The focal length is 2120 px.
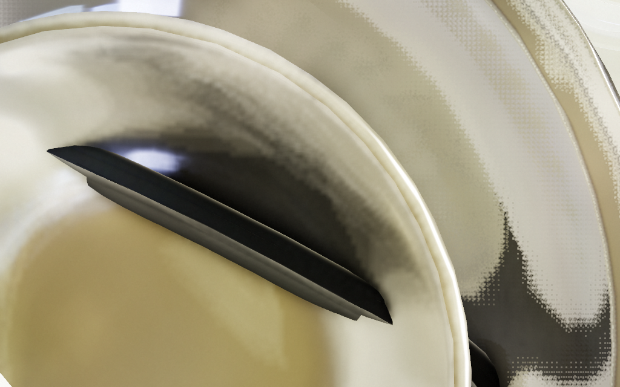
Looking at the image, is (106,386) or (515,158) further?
(106,386)

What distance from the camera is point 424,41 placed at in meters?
0.578

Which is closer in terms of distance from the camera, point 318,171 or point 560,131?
point 560,131

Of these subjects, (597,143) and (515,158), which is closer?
(597,143)

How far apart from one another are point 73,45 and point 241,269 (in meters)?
0.095

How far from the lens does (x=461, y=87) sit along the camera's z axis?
578mm

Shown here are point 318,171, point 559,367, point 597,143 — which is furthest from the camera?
point 318,171

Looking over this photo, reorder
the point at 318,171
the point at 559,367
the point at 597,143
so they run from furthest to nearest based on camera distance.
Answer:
the point at 318,171 > the point at 559,367 > the point at 597,143

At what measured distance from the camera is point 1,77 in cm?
57.9

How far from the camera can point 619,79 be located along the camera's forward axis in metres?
0.680

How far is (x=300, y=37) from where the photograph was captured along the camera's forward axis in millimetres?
608

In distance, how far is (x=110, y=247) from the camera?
2.066 feet

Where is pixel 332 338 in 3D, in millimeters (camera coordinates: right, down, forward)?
(7, 42, 618)

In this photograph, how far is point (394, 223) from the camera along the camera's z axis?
57.5 centimetres

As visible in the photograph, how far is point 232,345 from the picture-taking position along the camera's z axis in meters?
0.624

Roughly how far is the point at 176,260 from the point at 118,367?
3.6 cm

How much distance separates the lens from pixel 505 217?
0.586m

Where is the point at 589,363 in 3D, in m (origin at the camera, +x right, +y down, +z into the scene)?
(0.071, 0.043, 0.537)

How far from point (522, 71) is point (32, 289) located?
181 millimetres

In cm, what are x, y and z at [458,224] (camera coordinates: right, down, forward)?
(4.2, 0.9, 60.2)

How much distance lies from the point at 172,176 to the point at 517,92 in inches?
4.97

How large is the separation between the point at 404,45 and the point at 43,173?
0.379 ft

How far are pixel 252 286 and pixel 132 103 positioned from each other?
6.6cm
